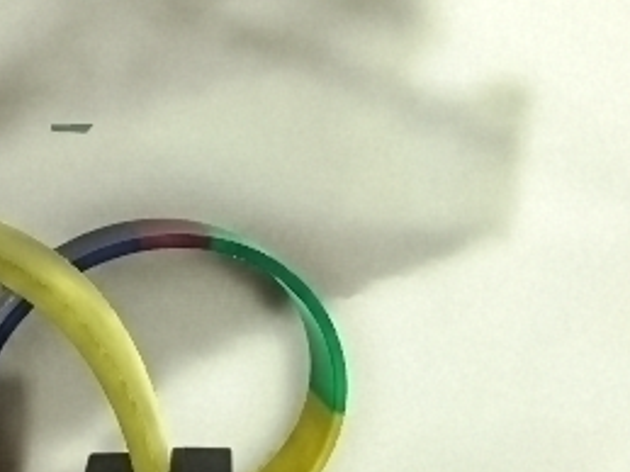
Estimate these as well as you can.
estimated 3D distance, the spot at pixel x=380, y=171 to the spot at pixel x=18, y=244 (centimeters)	8.6
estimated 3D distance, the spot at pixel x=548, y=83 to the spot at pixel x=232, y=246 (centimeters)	7.2
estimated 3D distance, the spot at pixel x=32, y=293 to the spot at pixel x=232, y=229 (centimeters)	7.2
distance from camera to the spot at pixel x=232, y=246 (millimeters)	132
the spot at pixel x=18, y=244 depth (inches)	3.1
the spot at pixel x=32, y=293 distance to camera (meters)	0.074
